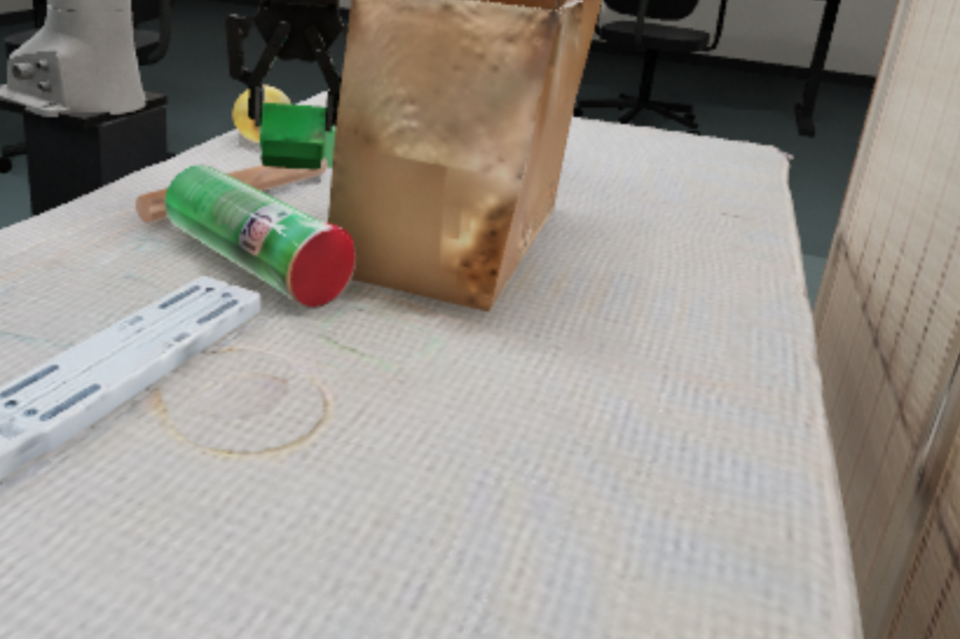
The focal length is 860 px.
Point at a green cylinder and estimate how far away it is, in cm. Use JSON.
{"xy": [317, 249], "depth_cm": 70.0}
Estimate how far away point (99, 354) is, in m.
0.601
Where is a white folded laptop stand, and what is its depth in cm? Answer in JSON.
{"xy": [90, 389], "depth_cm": 55.9}
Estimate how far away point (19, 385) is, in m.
0.558
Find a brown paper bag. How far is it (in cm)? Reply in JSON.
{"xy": [453, 125], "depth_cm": 68.4}
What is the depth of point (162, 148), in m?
1.304
